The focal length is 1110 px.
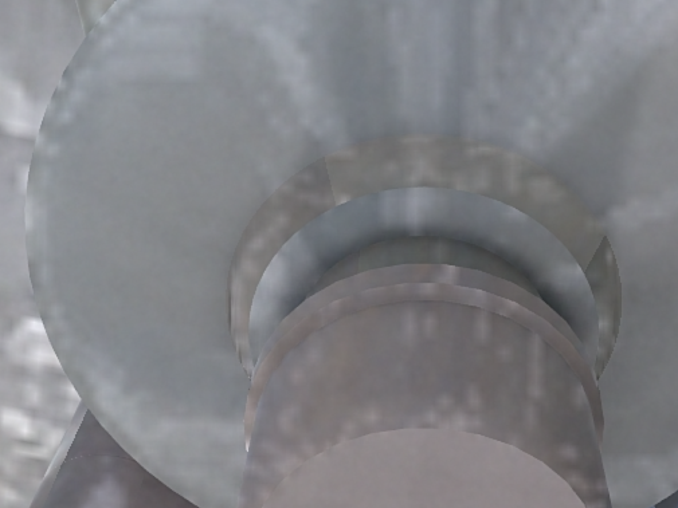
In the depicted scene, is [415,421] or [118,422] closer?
[415,421]

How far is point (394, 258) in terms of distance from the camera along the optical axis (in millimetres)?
99

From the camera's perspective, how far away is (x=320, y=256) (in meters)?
0.104

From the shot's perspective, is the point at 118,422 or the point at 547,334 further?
the point at 118,422

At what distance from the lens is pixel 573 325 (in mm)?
106

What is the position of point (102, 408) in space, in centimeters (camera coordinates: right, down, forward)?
(-2.7, 1.8, 13.0)

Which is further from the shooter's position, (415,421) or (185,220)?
(185,220)

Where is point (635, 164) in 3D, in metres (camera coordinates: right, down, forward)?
(0.028, -0.009, 0.105)

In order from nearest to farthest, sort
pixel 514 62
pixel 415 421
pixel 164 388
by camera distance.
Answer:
pixel 415 421, pixel 514 62, pixel 164 388

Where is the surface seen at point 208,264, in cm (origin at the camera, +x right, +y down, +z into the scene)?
(-1.3, 0.1, 11.2)

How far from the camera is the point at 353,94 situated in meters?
0.103

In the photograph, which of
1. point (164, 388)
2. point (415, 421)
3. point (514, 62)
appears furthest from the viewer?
point (164, 388)

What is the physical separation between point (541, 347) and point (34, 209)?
57 mm

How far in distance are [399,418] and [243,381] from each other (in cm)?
4.4

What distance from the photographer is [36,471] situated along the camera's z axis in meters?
0.333

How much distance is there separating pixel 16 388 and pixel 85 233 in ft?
0.703

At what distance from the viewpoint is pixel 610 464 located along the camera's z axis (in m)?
0.126

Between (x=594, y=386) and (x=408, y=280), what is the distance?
18mm

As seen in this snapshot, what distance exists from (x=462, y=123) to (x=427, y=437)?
0.117ft

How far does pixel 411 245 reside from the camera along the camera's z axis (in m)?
0.100

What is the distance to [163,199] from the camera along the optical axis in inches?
4.38

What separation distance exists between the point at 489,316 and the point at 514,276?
0.55 inches

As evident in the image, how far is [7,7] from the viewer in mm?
262
